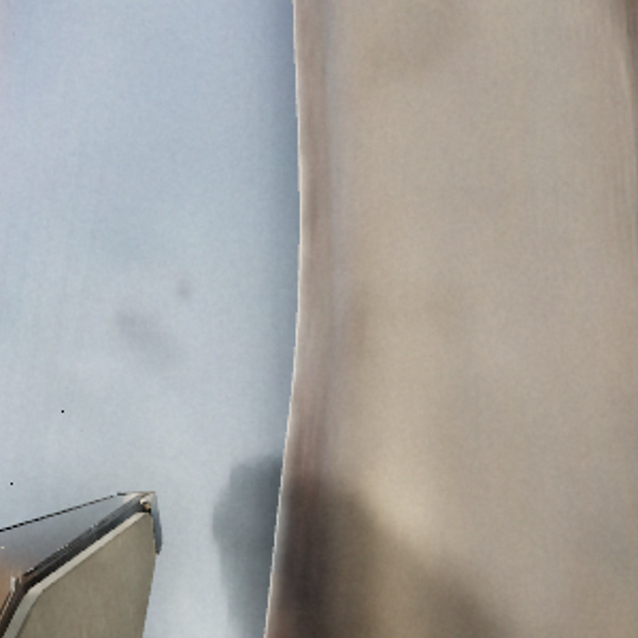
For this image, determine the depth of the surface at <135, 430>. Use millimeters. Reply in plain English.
Maybe 119 mm.
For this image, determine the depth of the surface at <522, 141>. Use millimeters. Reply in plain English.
Maybe 101 mm.
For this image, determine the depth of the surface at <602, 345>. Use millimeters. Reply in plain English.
Maybe 99 mm.
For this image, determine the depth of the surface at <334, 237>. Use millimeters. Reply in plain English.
Maybe 106 mm.
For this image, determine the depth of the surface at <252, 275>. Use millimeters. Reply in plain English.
Maybe 120 mm.
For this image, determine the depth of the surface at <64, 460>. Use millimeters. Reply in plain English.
Maybe 119 mm.
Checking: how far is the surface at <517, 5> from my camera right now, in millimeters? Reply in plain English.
Somewhere near 103 mm.
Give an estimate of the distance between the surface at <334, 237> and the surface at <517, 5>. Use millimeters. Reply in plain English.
Close to 25 mm.
